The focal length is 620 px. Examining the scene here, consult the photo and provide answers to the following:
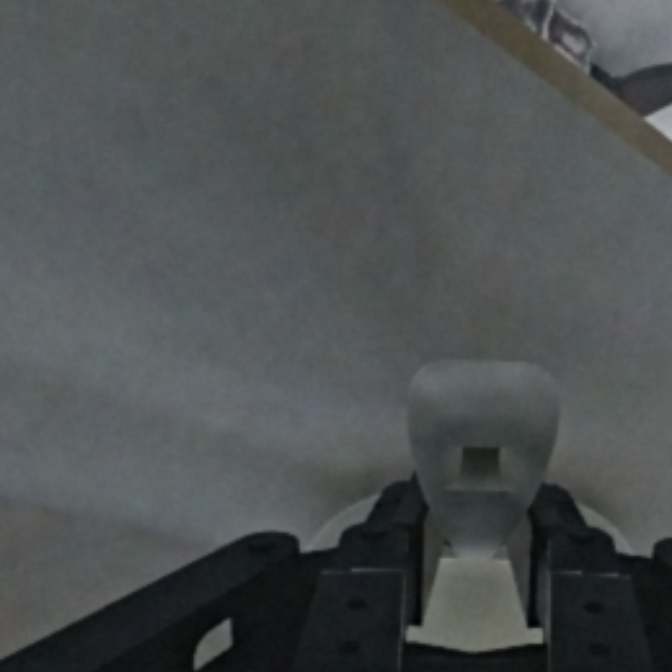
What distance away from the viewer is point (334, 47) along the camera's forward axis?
128mm

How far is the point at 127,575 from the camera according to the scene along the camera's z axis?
33.4cm

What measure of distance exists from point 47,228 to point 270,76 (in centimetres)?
8.0

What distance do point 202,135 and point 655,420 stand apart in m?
0.17

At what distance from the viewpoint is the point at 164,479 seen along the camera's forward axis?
0.971 ft

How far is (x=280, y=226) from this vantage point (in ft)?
0.55

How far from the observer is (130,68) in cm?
14.4

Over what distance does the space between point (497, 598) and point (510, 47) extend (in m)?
0.29

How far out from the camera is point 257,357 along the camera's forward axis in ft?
0.70

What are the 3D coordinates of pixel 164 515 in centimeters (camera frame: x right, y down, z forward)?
(-7.3, 8.8, 32.8)

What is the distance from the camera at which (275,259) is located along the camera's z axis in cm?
17.8

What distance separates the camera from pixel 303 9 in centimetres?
12.4

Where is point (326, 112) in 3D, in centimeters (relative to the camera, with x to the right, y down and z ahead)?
(0.2, -4.7, 14.0)

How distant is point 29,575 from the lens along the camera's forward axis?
1.054 ft

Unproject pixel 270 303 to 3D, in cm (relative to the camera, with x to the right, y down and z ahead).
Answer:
(-1.4, -0.9, 19.2)
